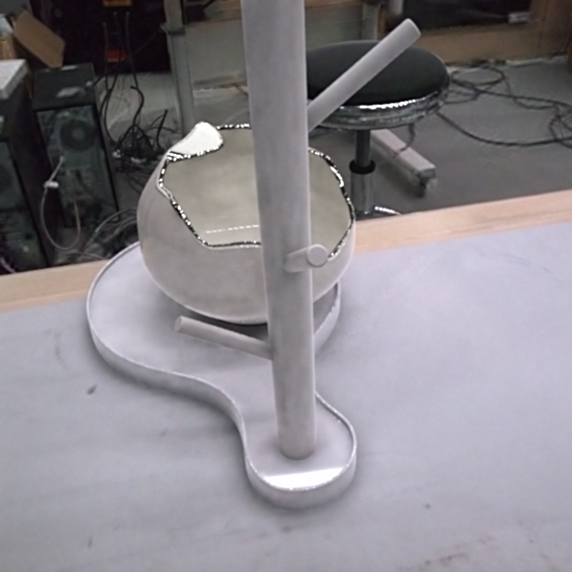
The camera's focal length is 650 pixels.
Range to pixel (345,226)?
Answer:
about 0.426 meters
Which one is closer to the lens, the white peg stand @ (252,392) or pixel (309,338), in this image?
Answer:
pixel (309,338)
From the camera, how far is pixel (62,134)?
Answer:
about 1.617 meters
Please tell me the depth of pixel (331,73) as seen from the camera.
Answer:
about 1.144 meters
